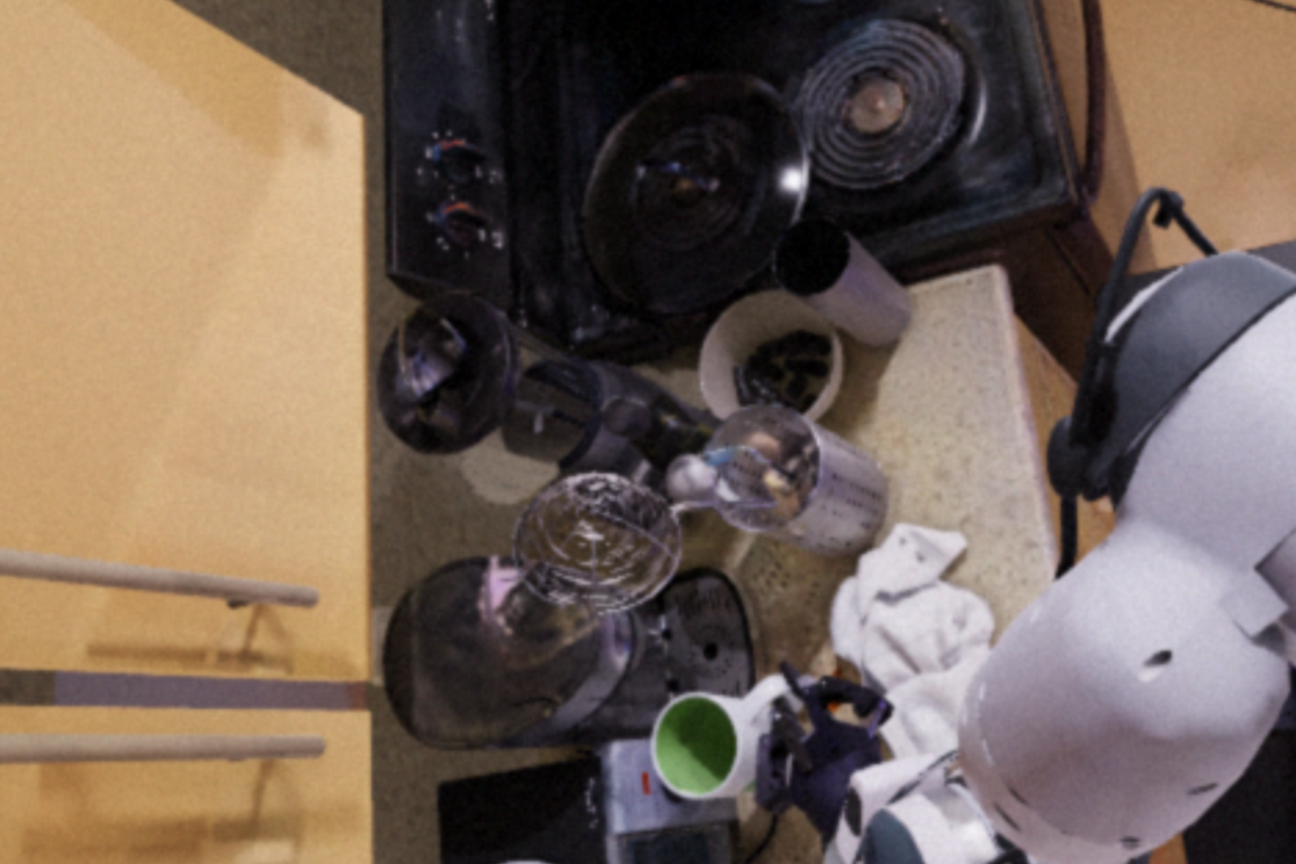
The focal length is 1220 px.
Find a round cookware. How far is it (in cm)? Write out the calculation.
Pixel: (704, 217)
Edge pixels: (627, 306), (760, 80)
Span in pixels = sqrt((760 - 627)^2 + (306 - 80)^2) = 262 px
Actual span ≈ 29.0 cm
Distance from the camera = focal length * actual span / span in pixels = 1220 * 29.0 / 262 = 135.0 cm
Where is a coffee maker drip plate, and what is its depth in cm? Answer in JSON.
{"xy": [674, 652], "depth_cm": 129.2}
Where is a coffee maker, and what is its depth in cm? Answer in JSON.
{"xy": [574, 660], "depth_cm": 100.5}
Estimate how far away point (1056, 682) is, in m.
0.476
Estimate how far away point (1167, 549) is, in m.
0.474
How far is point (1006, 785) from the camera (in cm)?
52.5
